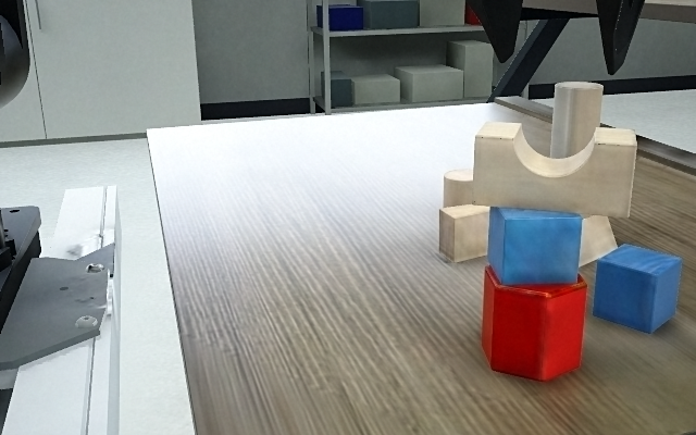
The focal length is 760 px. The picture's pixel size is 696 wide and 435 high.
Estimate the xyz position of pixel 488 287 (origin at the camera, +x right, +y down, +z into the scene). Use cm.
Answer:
(5.9, 3.0, 31.9)

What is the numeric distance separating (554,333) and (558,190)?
5.7cm

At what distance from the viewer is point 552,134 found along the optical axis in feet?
1.588

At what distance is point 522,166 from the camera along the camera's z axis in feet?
0.986

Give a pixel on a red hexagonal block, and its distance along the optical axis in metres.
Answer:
(510, 325), 0.308 metres

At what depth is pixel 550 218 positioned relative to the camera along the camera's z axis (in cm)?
29.7

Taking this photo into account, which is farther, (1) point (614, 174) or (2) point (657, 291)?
(2) point (657, 291)

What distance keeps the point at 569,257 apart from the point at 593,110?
0.638 feet

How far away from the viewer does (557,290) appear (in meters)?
0.300

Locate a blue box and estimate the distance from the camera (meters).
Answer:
(529, 256), 0.301 meters

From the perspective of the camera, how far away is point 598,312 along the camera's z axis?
363 millimetres

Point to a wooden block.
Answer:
[608, 189]

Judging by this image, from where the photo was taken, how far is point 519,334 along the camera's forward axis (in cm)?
30.8

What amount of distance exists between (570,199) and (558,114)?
7.50 inches

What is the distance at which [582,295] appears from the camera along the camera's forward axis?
0.307 m

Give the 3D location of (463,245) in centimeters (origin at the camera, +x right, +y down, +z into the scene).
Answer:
(6.6, 1.6, 43.3)

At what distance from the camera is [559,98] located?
472mm

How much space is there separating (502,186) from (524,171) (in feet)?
0.035

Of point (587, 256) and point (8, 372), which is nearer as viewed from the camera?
point (8, 372)

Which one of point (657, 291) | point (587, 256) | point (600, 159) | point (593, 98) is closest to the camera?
point (600, 159)
